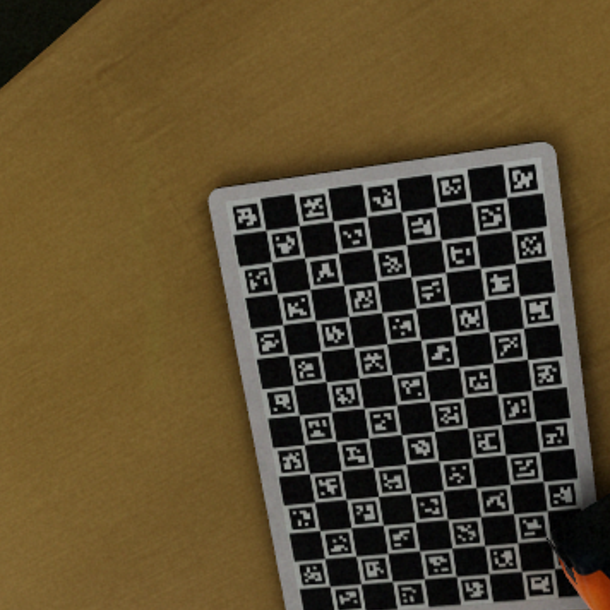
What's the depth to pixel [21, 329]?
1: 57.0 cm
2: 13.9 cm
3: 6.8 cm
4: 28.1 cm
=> 1
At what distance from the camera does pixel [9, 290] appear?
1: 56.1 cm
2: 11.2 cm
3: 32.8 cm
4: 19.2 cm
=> 1
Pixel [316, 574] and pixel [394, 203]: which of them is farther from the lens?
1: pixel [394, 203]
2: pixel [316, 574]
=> 2
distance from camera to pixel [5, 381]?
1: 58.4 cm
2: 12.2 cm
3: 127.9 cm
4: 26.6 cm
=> 1
